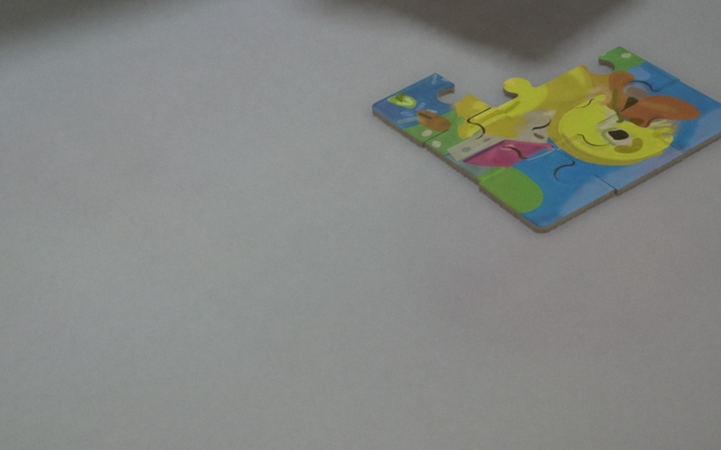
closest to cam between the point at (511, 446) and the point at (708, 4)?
the point at (511, 446)
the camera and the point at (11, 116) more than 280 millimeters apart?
yep
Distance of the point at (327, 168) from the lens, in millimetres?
roughly 422 millimeters
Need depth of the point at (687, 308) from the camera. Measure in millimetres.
roughly 359 millimeters
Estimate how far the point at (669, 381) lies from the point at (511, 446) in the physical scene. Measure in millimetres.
roughly 47 millimeters
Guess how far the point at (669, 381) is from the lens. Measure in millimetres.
roughly 339 millimeters
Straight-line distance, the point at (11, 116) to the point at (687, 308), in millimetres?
roughly 245 millimeters
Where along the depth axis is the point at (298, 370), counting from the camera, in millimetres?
roughly 352 millimeters
